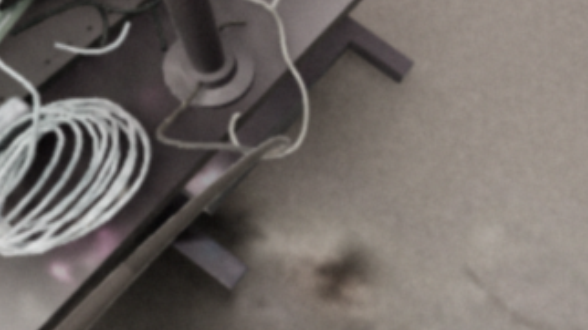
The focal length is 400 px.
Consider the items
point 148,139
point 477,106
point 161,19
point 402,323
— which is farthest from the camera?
point 477,106

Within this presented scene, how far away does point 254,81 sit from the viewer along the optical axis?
43.4 centimetres

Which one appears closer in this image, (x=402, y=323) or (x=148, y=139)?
(x=148, y=139)

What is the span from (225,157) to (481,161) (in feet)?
2.526

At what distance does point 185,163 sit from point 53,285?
14.6cm

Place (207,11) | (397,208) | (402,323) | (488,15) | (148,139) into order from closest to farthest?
(207,11)
(148,139)
(402,323)
(397,208)
(488,15)

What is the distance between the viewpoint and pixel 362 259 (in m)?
1.081

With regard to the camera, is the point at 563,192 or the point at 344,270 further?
the point at 563,192

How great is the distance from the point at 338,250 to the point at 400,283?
0.195 metres

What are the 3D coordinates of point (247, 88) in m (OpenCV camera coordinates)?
(-0.044, -0.076, 0.424)

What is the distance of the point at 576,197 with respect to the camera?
1153 mm

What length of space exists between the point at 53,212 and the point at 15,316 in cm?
9.1

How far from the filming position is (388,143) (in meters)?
1.211

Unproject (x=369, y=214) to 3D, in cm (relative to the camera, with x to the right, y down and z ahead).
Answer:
(22.1, 14.3, 112.9)

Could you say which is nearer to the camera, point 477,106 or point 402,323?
point 402,323

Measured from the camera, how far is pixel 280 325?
1.020 m

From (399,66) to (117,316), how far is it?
1.041 m

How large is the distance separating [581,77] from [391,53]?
71.0 centimetres

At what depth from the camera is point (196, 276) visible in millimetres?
1066

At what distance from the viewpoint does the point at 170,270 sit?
1.071 m

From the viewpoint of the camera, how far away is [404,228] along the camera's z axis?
1114 millimetres

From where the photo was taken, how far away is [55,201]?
0.387 m

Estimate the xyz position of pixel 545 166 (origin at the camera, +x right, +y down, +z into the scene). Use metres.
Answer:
(0.808, 0.004, 1.190)
